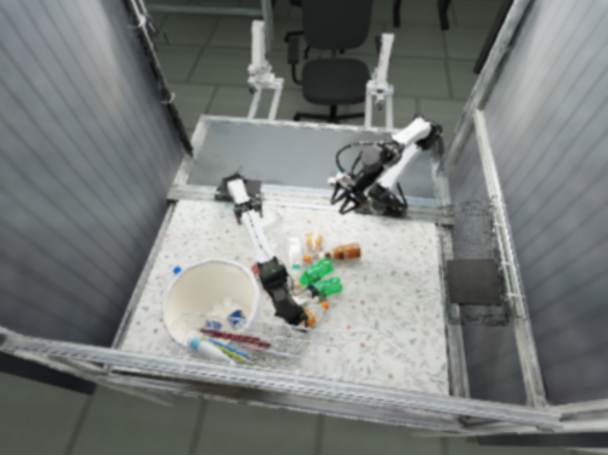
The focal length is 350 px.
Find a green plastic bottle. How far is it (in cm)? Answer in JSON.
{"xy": [318, 275], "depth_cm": 126.4}
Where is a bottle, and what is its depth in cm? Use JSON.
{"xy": [292, 259], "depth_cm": 129.8}
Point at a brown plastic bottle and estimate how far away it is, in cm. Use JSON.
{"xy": [345, 252], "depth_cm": 131.0}
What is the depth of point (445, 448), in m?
1.649
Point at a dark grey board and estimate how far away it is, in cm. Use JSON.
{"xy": [478, 279], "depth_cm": 99.4}
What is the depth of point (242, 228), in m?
1.443
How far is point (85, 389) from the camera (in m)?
1.132
